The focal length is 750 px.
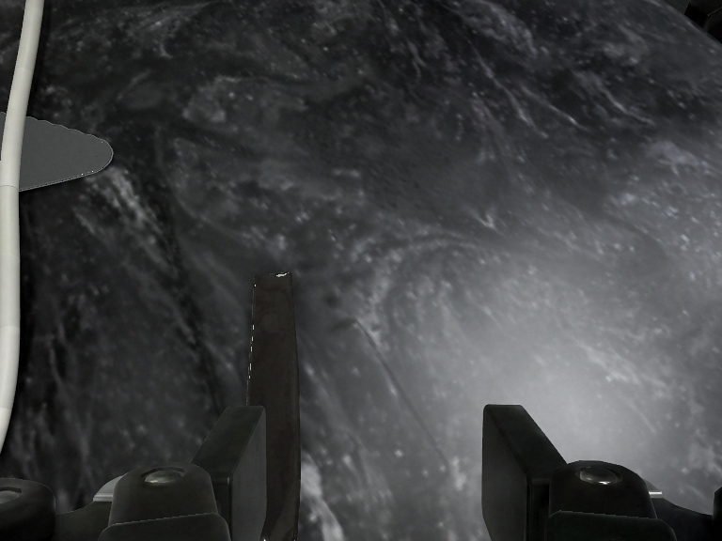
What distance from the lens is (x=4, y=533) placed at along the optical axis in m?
0.082

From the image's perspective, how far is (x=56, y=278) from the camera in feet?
1.087

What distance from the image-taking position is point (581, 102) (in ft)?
1.169

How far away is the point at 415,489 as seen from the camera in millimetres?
277

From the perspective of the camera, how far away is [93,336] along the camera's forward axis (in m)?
0.317

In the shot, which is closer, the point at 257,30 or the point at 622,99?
the point at 622,99

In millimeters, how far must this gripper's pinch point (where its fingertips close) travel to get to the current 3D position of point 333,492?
147

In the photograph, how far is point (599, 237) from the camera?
0.322 metres

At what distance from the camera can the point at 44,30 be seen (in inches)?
15.97

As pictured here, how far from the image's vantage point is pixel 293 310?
1.015 ft

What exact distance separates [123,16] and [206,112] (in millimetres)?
87

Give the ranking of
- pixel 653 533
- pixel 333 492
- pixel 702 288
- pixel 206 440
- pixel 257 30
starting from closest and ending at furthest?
pixel 653 533, pixel 206 440, pixel 333 492, pixel 702 288, pixel 257 30

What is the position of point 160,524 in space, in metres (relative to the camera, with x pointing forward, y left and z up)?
(0.070, 0.019, -0.024)

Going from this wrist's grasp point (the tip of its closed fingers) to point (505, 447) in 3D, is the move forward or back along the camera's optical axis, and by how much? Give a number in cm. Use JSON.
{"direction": "back", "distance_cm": 2.3}

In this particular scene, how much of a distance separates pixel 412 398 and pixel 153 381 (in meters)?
0.106

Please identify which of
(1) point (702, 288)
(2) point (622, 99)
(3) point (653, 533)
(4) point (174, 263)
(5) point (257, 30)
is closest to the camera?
(3) point (653, 533)

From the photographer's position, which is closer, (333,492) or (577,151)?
(333,492)

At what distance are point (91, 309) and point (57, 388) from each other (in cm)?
3.6

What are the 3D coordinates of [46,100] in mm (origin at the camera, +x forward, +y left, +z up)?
(381, 161, 87)

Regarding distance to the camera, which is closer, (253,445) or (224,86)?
(253,445)

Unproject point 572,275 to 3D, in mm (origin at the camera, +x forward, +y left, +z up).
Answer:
(314, -89, -2)

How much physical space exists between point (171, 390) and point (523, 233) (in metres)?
0.163

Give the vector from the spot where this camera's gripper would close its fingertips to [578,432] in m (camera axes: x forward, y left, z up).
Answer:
(0.142, -0.080, -0.027)

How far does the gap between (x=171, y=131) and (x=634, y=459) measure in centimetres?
25.4

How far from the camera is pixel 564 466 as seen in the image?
0.097 m

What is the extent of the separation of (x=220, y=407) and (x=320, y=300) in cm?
6.0

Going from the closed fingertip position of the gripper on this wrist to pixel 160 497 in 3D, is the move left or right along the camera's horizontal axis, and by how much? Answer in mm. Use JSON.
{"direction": "left", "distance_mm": 26}
